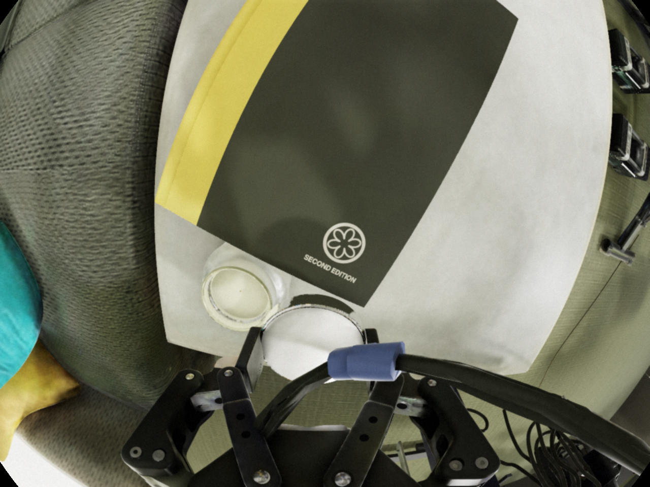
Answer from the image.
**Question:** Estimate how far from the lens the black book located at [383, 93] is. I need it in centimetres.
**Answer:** Close to 13.1 centimetres.

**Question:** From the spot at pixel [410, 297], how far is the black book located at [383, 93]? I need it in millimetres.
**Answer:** Approximately 207 millimetres.

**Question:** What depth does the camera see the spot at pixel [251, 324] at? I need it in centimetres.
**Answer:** Somewhere near 21.6 centimetres.

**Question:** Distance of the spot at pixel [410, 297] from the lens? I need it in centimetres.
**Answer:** About 27.2 centimetres.

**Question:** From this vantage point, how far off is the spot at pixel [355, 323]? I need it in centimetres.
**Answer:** I'd say 14.3 centimetres.

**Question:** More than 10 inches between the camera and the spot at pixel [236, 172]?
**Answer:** No

